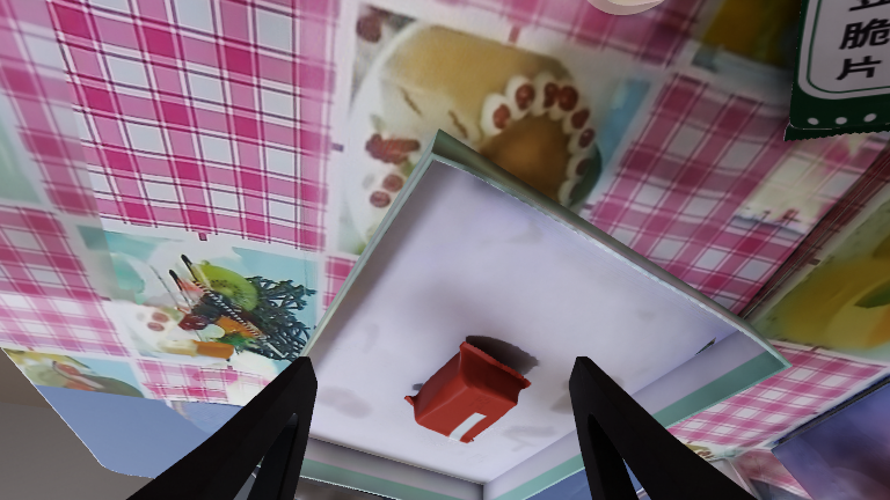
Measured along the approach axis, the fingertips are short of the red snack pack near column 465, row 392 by 0.063 metres.
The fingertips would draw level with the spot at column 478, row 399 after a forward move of 0.063 metres.
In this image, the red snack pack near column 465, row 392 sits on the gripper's right.
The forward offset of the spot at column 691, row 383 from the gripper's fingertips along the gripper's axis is 0.077 metres.
